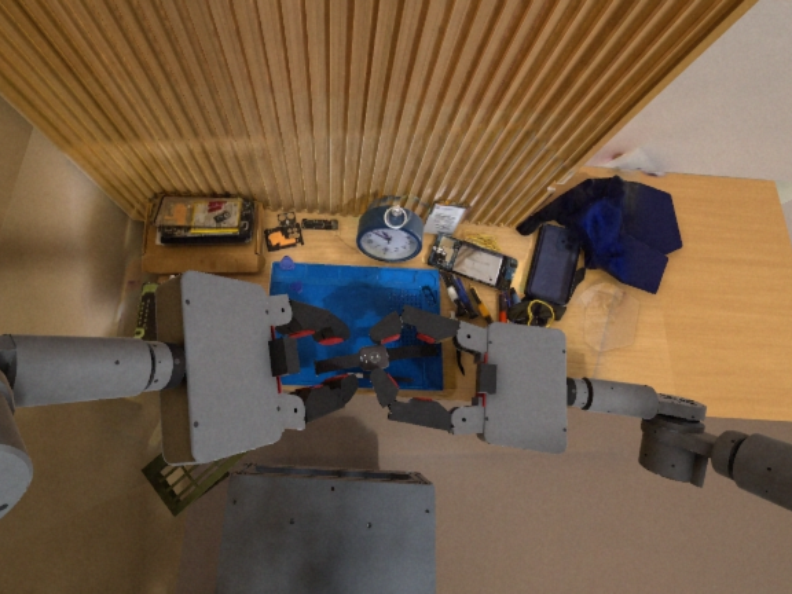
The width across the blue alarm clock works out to 11 cm.
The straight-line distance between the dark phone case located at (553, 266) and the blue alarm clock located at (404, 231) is 33 cm.
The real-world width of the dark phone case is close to 9 cm.
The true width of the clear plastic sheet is 10 cm.
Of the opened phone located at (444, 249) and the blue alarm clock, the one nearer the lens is the blue alarm clock.
